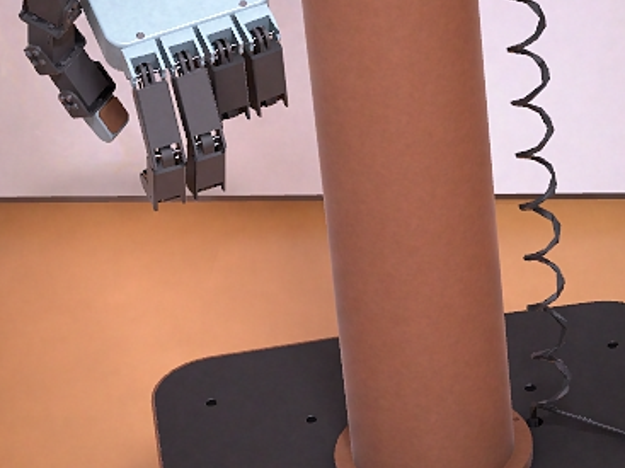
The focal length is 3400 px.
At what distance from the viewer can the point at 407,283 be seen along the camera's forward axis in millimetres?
3084

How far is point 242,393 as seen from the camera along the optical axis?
3405 millimetres

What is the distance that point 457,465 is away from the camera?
3.194 m

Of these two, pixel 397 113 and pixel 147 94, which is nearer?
pixel 147 94

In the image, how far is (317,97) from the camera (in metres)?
3.037

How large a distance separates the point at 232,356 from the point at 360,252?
0.414 m

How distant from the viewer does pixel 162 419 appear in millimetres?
3381

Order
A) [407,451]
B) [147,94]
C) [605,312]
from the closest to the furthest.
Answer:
[147,94], [407,451], [605,312]

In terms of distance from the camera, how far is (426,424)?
3.165 metres

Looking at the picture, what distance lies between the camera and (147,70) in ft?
6.823

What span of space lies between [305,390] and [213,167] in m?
1.306

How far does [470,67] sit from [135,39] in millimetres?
965

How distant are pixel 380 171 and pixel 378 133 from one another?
0.127ft

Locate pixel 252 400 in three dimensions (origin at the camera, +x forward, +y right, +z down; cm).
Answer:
(339.3, -5.9, 16.6)

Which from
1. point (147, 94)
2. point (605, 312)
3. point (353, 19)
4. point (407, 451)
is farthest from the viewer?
point (605, 312)

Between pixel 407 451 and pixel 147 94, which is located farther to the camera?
pixel 407 451

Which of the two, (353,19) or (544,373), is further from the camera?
(544,373)

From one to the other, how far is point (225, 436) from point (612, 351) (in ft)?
1.307

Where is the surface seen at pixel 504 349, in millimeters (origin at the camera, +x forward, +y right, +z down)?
(3195, 181, 109)

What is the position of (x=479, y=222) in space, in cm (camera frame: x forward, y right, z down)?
(308.6, 15.1, -1.1)

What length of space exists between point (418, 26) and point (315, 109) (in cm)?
15.3

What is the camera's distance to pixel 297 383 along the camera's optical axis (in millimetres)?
3411

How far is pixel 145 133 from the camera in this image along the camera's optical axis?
2.077 m
